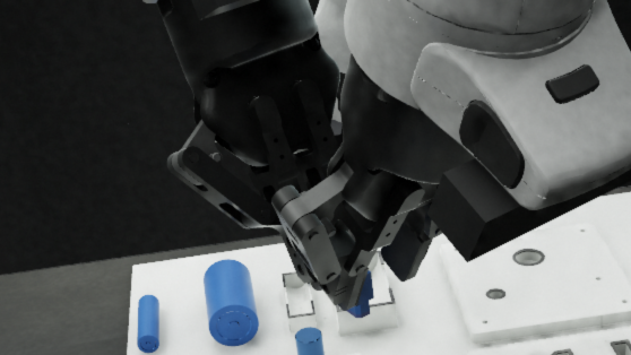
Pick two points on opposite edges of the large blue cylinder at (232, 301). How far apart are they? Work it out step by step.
Physical size ≈ 3.3 cm
Edges: (205, 305), (255, 299)
Size in pixels = sqrt((255 - 205)^2 + (305 - 299)^2) = 50 px
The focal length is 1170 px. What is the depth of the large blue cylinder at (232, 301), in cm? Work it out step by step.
Depth = focal length * physical size / size in pixels = 1170 * 3.3 / 50 = 77.2 cm
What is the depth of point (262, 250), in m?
0.875
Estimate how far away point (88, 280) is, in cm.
88.1
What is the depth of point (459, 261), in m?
0.812
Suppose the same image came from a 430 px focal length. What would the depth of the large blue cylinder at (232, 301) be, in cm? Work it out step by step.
Depth = focal length * physical size / size in pixels = 430 * 3.3 / 50 = 28.4 cm
